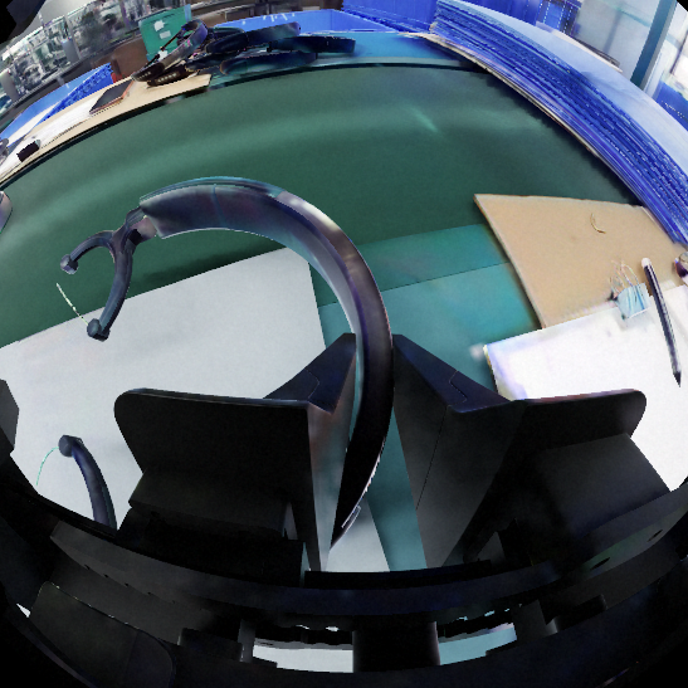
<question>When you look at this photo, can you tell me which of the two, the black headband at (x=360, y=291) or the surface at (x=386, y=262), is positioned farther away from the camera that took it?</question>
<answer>The surface at (x=386, y=262).</answer>
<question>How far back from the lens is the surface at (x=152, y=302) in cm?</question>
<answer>17.9 cm.</answer>
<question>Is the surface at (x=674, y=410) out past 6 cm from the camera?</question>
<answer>Yes.</answer>
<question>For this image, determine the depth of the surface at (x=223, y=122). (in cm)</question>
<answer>30.0 cm.</answer>
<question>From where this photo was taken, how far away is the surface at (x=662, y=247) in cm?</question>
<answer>21.6 cm.</answer>
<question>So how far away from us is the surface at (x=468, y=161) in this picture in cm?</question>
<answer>26.4 cm.</answer>
